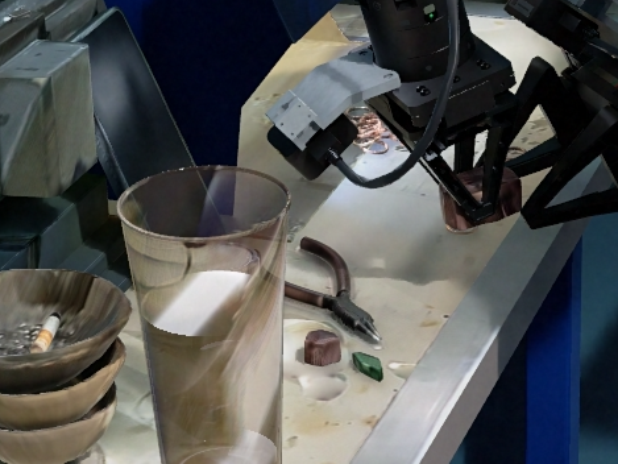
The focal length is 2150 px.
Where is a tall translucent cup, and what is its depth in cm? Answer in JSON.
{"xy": [231, 328], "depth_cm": 106.3}
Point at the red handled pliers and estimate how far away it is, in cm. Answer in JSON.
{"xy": [327, 253], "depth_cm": 135.3}
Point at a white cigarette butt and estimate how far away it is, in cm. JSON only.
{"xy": [54, 320], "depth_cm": 115.3}
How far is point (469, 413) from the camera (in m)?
1.224
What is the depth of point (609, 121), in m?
1.229
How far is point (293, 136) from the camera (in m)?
1.195
